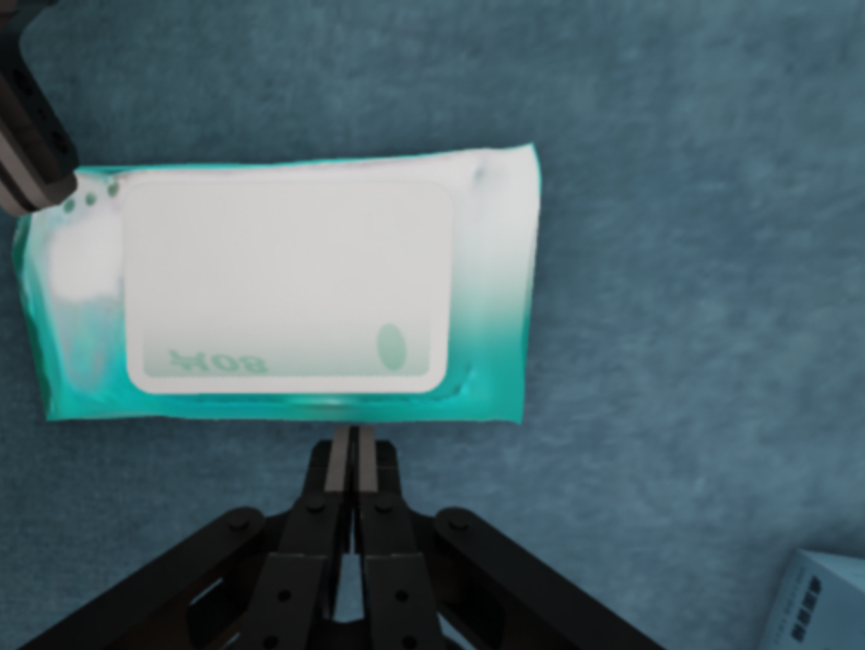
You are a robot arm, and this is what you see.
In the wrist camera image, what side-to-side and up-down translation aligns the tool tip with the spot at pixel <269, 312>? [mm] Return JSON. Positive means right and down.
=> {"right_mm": -28, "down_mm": -50}
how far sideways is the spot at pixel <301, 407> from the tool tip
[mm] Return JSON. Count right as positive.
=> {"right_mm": -19}
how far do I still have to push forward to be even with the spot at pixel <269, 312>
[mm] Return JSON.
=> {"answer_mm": 11}
